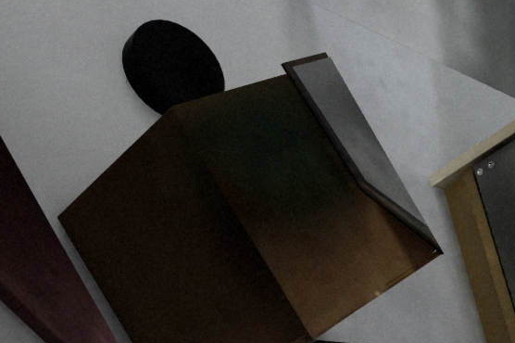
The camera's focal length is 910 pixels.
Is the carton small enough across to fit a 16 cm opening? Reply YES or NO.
NO
